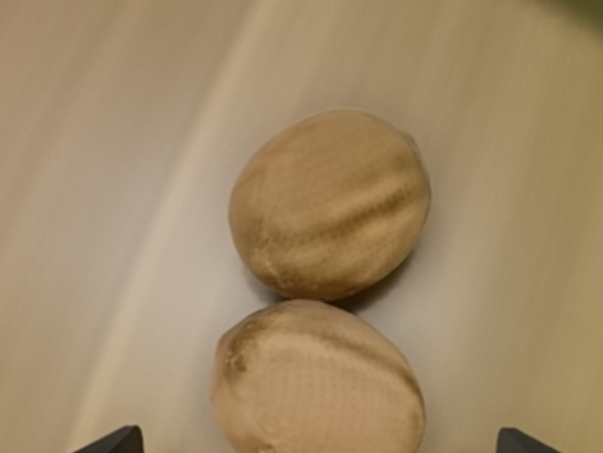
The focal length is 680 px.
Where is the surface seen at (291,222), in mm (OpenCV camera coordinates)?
(-2, -1, 104)

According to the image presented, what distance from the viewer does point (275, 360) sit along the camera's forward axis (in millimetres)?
99

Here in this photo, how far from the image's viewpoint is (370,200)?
0.10 metres

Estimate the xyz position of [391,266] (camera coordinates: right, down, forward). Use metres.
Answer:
(0.015, 0.007, 0.114)

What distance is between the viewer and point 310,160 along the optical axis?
10.5cm

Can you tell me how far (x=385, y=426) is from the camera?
0.10 m

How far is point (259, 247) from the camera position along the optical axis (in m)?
0.11

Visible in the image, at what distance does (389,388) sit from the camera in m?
0.10

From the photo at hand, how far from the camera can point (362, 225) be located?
0.343 feet

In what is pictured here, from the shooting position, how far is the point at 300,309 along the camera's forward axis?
10.7 centimetres

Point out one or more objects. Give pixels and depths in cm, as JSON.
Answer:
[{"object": "brown walnut", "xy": [296, 385], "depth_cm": 9.7}]
